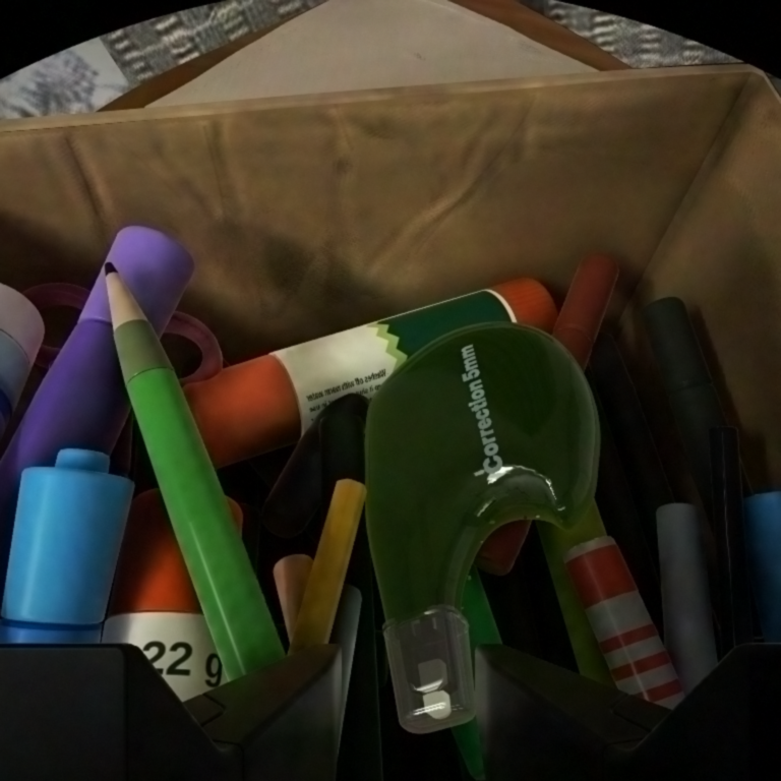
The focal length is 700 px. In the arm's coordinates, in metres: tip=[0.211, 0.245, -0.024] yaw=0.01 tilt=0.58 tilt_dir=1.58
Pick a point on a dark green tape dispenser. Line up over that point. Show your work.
Dark green tape dispenser: at (493, 426)
Spot straight below the gripper: (406, 697)
Gap right in the image ≈ 0.017 m
Gap up in the image ≈ 0.048 m
Image right, in the arm's axes = (cos(yaw), sin(yaw)) = (cos(0.01), sin(0.01)) = (1.000, 0.010)
Image up, in the arm's axes = (-sin(yaw), cos(yaw)) = (-0.010, 1.000)
Move = gap right · image right + gap up · image up = 0.017 · (1.000, 0.010) + 0.048 · (-0.010, 1.000) = (0.017, 0.048) m
Target = tip + move = (0.211, 0.245) + (0.017, 0.048) = (0.228, 0.293) m
Distance to move = √(0.017² + 0.048²) = 0.051 m
Lined up before the move (within 0.02 m)? 0.051 ≥ 0.02, so no
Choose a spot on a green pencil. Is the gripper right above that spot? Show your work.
Green pencil: at (207, 542)
Spot straight below the gripper: (406, 697)
Gap right in the image ≈ -0.033 m
Gap up in the image ≈ 0.020 m
Image right, in the arm's axes = (cos(yaw), sin(yaw)) = (cos(0.01), sin(0.01)) = (1.000, 0.010)
Image up, in the arm's axes = (-sin(yaw), cos(yaw)) = (-0.010, 1.000)
Move = gap right · image right + gap up · image up = -0.033 · (1.000, 0.010) + 0.020 · (-0.010, 1.000) = (-0.033, 0.020) m
Target = tip + move = (0.211, 0.245) + (-0.033, 0.020) = (0.178, 0.265) m
Distance to move = √((-0.033)² + 0.020²) = 0.039 m
Lined up (within 0.02 m)? 0.039 ≥ 0.02, so no
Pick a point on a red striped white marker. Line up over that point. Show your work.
Red striped white marker: at (627, 620)
Spot straight below the gripper: (406, 697)
Gap right in the image ≈ 0.045 m
Gap up in the image ≈ 0.017 m
Image right, in the arm's axes = (cos(yaw), sin(yaw)) = (cos(0.01), sin(0.01)) = (1.000, 0.010)
Image up, in the arm's axes = (-sin(yaw), cos(yaw)) = (-0.010, 1.000)
Move = gap right · image right + gap up · image up = 0.045 · (1.000, 0.010) + 0.017 · (-0.010, 1.000) = (0.045, 0.017) m
Target = tip + move = (0.211, 0.245) + (0.045, 0.017) = (0.256, 0.262) m
Distance to move = √(0.045² + 0.017²) = 0.048 m
Lined up before the move (within 0.02 m)? 0.048 ≥ 0.02, so no
